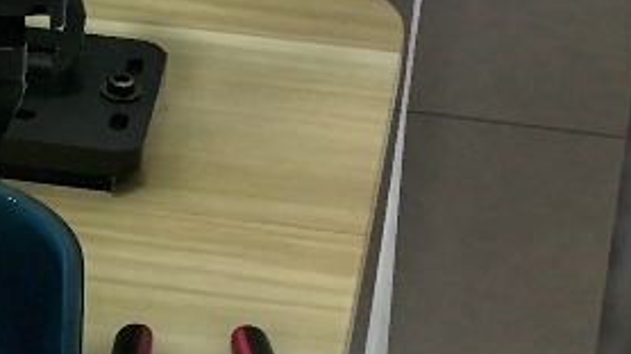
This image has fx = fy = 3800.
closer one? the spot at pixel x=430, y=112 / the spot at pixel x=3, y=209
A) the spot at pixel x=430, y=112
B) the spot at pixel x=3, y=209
B
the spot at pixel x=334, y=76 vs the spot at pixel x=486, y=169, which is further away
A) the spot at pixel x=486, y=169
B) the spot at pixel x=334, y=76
A
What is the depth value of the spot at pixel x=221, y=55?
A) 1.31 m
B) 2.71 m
A
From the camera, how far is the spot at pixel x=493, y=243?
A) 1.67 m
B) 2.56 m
B
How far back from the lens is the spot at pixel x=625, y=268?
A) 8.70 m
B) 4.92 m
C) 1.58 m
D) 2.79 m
C
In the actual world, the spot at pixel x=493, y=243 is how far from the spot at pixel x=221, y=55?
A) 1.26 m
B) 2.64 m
A
